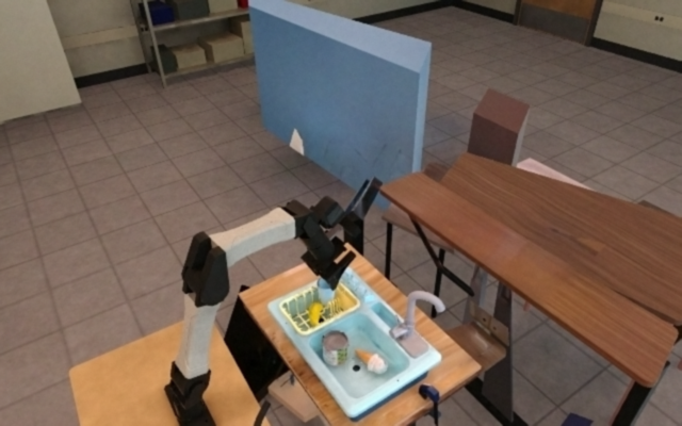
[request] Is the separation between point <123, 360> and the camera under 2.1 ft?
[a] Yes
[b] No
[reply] [b] No
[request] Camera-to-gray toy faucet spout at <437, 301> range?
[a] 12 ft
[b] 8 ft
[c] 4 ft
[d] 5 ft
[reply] [c] 4 ft
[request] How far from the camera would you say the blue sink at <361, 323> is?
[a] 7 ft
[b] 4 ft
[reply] [b] 4 ft
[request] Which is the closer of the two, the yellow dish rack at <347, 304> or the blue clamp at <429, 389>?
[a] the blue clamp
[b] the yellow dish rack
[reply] [a] the blue clamp
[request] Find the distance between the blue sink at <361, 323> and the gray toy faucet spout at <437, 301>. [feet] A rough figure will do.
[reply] 1 ft
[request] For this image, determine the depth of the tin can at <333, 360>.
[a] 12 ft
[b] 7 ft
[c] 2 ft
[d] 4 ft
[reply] [d] 4 ft
